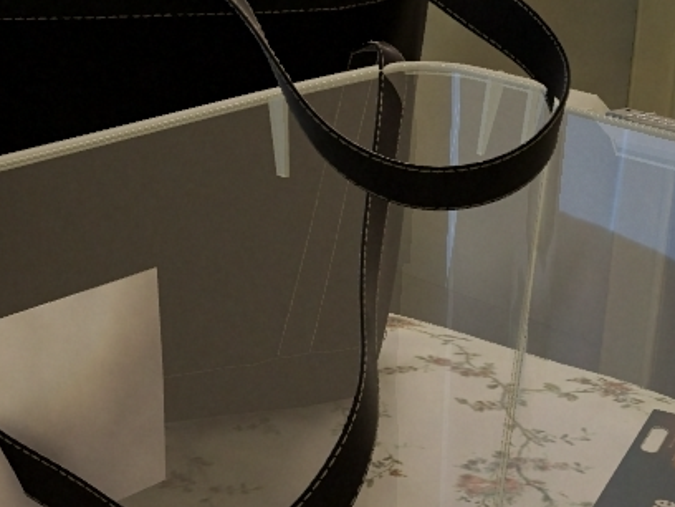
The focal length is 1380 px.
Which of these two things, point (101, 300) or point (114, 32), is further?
point (114, 32)

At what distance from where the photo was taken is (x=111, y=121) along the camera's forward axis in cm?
65.1

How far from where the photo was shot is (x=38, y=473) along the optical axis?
55.3cm

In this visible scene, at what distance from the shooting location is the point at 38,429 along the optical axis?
22.11 inches

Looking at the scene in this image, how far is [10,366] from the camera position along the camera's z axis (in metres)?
0.546

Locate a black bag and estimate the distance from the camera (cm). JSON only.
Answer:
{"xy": [83, 62], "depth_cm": 62.9}

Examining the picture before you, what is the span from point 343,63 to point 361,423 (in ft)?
0.785

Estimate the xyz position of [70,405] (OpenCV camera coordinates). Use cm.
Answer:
(-11.1, 6.3, 57.1)

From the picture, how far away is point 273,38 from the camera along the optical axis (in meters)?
0.664

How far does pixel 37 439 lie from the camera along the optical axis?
22.13 inches

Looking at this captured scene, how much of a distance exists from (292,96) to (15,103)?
0.471 feet

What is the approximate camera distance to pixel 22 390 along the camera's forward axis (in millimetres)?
552

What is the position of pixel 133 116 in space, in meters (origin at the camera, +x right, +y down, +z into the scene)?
(-0.097, -0.065, 0.653)

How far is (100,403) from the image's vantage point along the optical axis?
583mm

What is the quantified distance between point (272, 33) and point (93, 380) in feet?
0.632
